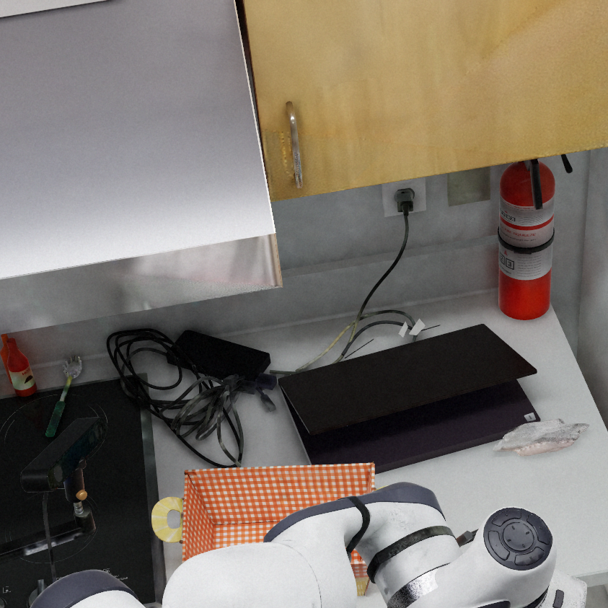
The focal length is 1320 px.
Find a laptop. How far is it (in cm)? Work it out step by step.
Location: (365, 398)
Edges: (297, 434), (536, 370)
Apparent size = sqrt((536 - 297)**2 + (434 - 370)**2) = 247 px
Actual size ~ 37.3 cm
Distance from the camera = focal length * actual size / apparent size = 1320 * 37.3 / 247 = 199.3 cm
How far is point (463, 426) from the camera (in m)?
2.003
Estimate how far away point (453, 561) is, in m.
1.334
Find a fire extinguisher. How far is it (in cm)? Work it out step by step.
Location: (518, 182)
Edges: (498, 238), (553, 239)
Apparent size = sqrt((553 - 498)**2 + (239 - 238)**2) = 55 px
Actual size ~ 8.6 cm
Distance from the camera = focal length * actual size / apparent size = 1320 * 8.6 / 55 = 206.4 cm
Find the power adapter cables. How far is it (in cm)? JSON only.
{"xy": [204, 357], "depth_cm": 216.2}
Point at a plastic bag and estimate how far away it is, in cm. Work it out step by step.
Location: (516, 439)
Edges: (494, 444), (586, 430)
Apparent size = sqrt((586 - 494)**2 + (444 - 430)**2) = 93 px
Actual size ~ 13.8 cm
Distance from the camera = focal length * actual size / apparent size = 1320 * 13.8 / 93 = 195.9 cm
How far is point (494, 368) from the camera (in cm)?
198.3
